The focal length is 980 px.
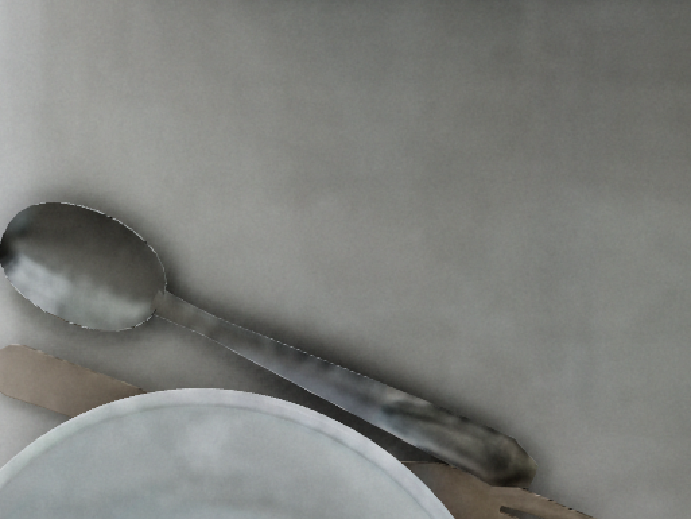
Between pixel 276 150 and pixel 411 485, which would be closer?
pixel 411 485

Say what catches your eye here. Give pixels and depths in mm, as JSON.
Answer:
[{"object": "wooden fork", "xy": [480, 499], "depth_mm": 237}, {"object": "steel teaspoon", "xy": [112, 289], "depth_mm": 251}]

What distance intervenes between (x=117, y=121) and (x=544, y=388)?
12.7 cm

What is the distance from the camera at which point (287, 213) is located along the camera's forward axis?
0.248 m

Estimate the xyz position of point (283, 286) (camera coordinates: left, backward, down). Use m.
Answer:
(0.016, -0.248, 0.007)

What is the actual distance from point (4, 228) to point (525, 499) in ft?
0.491

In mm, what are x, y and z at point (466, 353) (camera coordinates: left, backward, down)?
(-30, -241, 23)

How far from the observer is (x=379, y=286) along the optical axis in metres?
0.245

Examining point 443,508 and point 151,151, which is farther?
point 151,151

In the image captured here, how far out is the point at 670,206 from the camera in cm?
23.6

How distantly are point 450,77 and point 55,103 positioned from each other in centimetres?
10.2

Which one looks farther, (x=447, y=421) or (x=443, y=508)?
(x=447, y=421)

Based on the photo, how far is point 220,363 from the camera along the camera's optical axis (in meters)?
0.249

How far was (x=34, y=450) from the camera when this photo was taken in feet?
0.701

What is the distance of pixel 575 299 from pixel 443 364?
0.117ft

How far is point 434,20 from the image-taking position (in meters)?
0.244

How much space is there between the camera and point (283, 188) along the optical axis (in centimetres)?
24.8

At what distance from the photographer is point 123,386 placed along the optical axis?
0.250 m
